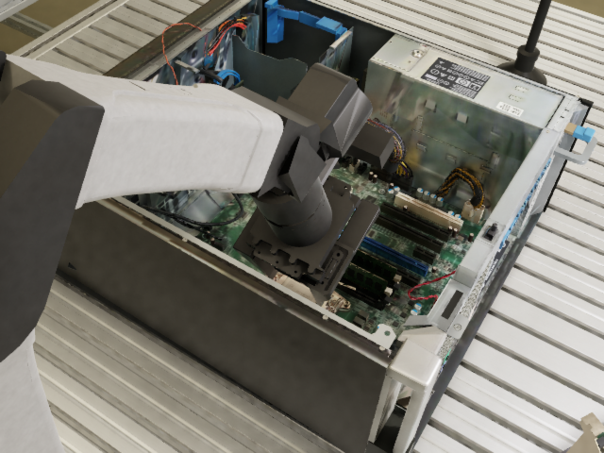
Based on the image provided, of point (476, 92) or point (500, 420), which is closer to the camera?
point (500, 420)

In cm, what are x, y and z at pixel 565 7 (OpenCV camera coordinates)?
(46.0, -38.3, 120.3)

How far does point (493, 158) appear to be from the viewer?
769 mm

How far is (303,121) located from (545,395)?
0.408 metres

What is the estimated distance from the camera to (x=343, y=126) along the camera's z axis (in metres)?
0.549

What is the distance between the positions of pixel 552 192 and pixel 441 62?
0.213 metres

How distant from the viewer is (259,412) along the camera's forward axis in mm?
669

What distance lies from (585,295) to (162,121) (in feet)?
1.974

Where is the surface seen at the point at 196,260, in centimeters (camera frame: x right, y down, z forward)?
(-8.7, 2.8, 57.3)

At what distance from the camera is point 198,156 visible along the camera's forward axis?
1.283ft

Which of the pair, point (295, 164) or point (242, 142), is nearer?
point (242, 142)

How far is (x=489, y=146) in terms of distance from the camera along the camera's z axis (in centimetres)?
76.3

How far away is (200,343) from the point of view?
2.215 ft

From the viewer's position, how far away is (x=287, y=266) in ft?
2.050

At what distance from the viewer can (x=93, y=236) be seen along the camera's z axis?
660 millimetres

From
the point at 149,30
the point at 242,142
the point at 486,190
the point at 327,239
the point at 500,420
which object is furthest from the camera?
the point at 149,30

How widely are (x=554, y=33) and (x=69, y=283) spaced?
0.873 m
